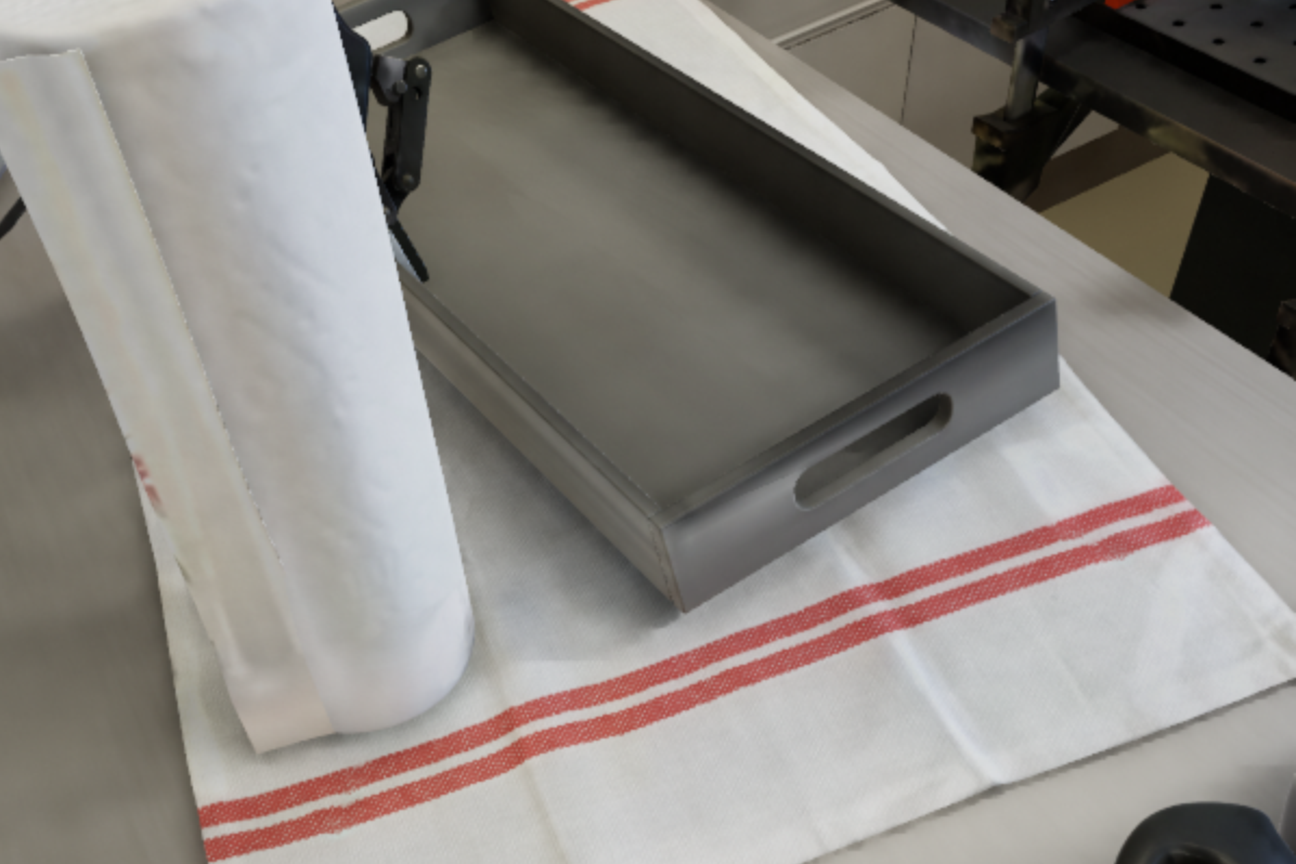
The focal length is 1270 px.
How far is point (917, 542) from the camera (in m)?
0.51
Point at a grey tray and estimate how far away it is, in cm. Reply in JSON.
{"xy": [577, 193], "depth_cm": 65.5}
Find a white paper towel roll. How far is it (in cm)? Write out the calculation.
Location: (258, 308)
Edge pixels: (93, 358), (398, 282)
Apparent size = √((398 - 93)² + (358 - 282)²) = 314 px
True size ≈ 8.9 cm
Depth = focal length × true size / apparent size = 1270 × 8.9 / 314 = 36.0 cm
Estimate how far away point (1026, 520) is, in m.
0.51
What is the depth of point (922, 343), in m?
0.56
